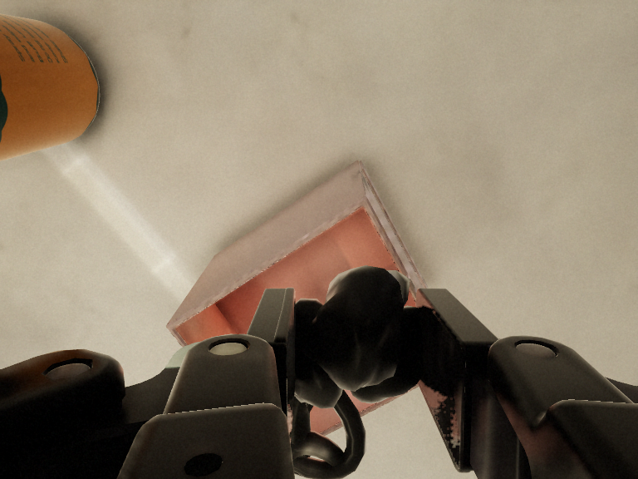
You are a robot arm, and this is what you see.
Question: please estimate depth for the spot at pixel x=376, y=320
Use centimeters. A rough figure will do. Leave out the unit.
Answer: 8

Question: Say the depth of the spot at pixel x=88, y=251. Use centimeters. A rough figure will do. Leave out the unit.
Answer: 21

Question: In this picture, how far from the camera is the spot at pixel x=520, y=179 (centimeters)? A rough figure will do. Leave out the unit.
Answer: 20

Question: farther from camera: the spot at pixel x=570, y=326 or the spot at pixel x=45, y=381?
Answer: spot at pixel x=570, y=326

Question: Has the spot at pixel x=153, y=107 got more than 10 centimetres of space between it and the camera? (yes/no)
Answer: Yes.

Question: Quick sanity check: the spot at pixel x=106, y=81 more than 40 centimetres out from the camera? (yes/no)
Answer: No.

